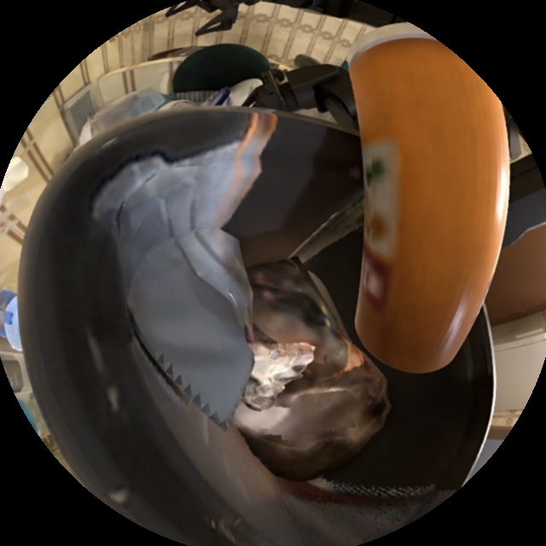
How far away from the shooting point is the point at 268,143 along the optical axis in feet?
0.18

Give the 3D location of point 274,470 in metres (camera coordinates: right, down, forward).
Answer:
(0.001, 0.143, 0.091)

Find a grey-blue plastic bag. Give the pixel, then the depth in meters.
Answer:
(203, 305), 0.060 meters

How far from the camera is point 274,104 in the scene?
21.8 cm

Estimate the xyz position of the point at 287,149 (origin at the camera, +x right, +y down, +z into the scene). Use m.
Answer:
(0.005, -0.045, 0.062)

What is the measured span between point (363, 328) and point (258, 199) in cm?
7.7

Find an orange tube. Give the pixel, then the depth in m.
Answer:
[418, 146], 0.036 m

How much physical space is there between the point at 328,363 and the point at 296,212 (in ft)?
0.32

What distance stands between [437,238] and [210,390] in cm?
7.4

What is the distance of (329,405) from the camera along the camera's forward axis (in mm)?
106

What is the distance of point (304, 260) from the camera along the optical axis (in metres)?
0.19

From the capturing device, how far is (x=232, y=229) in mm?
88

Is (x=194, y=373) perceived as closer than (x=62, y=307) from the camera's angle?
No

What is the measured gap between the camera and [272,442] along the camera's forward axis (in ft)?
0.29

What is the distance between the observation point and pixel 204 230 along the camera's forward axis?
0.243 ft

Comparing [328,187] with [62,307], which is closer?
[62,307]

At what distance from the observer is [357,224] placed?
134 millimetres

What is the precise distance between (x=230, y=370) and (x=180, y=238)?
0.05m

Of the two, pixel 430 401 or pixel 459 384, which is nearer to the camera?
pixel 459 384
